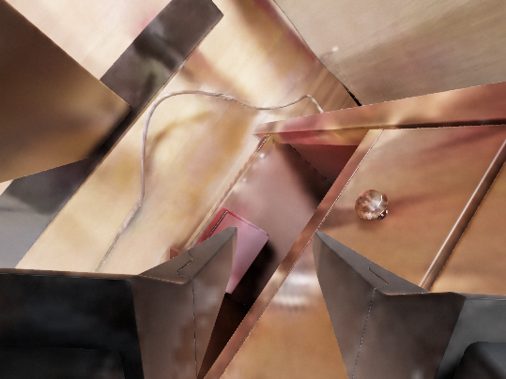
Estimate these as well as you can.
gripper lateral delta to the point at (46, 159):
22.1 cm left
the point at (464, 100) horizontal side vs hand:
right
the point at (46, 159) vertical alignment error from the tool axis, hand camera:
2.4 cm up
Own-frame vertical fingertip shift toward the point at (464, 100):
up
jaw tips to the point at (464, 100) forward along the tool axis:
9.0 cm
